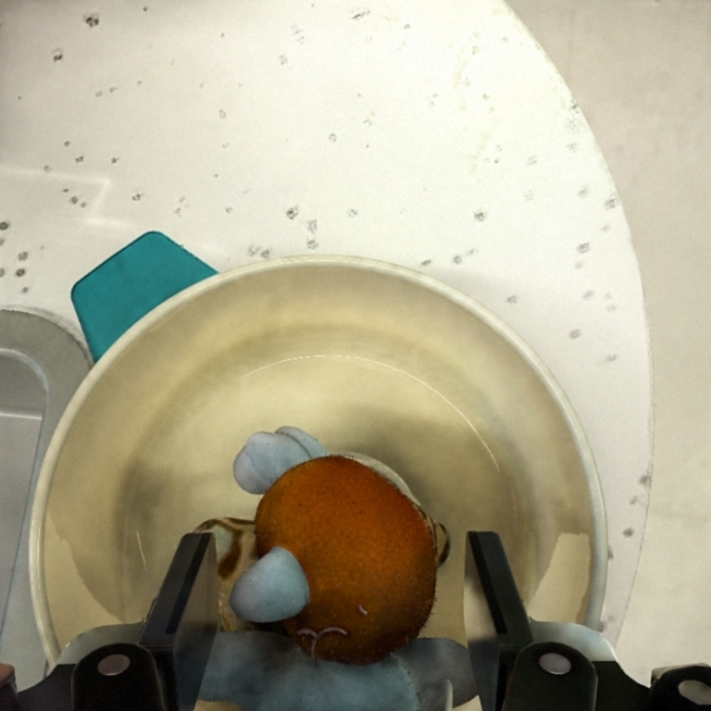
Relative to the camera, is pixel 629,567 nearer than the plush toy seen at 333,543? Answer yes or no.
No
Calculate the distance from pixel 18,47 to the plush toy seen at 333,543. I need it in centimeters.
Roughly 21.0cm
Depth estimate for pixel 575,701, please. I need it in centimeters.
Roughly 10.5cm
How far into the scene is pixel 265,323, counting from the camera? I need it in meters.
Roughly 0.214m
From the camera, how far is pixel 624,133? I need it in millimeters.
Roughly 883mm
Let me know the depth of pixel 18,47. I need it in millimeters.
Roughly 261mm
